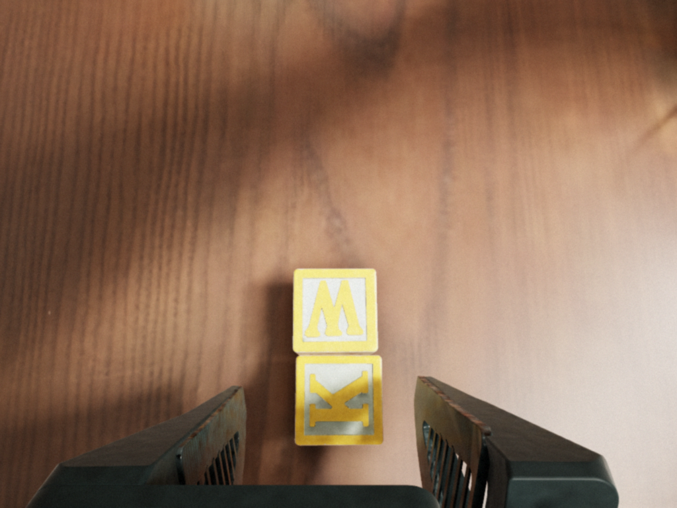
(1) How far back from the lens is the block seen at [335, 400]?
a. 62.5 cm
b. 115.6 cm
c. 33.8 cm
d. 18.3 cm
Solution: d
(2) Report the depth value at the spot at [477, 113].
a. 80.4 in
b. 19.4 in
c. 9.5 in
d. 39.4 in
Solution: c
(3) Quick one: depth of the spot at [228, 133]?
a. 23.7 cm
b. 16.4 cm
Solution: a
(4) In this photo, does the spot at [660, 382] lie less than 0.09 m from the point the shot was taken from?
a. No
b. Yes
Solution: a
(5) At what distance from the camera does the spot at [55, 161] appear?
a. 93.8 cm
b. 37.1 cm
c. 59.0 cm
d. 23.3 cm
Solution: d
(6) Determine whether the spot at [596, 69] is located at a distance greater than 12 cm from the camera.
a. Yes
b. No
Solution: a
